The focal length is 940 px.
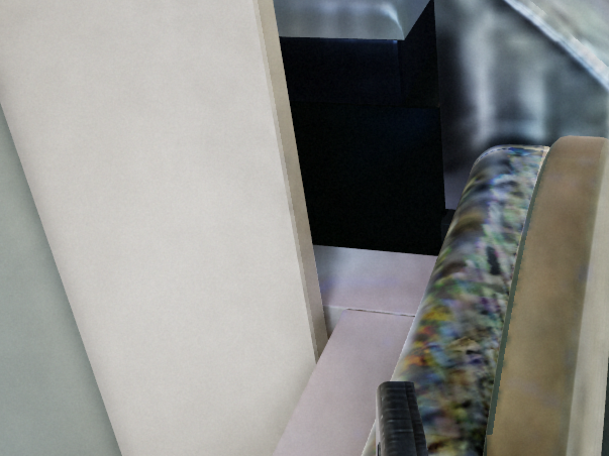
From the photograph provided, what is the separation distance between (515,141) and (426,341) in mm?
97

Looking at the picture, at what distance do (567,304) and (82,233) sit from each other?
0.582ft

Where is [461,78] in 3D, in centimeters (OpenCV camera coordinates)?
(4.7, -4.5, 28.2)

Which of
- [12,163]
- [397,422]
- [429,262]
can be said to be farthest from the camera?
[429,262]

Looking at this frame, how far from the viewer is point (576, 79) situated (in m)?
0.270

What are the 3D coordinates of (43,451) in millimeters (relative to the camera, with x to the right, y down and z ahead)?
(-80, 69, 297)

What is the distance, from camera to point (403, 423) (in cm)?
14.5

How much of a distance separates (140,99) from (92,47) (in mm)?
18

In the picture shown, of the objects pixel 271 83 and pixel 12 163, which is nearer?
pixel 271 83

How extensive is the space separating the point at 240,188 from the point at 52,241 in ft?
0.232

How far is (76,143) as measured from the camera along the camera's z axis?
266 mm

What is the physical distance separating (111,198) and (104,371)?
0.072 m

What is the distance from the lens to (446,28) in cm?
27.4

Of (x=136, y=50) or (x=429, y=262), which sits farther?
(x=429, y=262)

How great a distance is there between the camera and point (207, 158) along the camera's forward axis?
0.254 meters

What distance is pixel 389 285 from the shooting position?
295mm

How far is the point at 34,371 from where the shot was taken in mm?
290

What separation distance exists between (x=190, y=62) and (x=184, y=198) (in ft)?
0.139

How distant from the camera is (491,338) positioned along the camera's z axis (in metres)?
0.212

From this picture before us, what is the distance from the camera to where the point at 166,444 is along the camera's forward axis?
32.9 centimetres

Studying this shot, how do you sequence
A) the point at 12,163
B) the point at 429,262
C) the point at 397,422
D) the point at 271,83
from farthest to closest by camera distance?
1. the point at 429,262
2. the point at 12,163
3. the point at 271,83
4. the point at 397,422

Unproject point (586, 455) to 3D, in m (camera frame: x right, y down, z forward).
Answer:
(0.059, 0.048, 0.193)
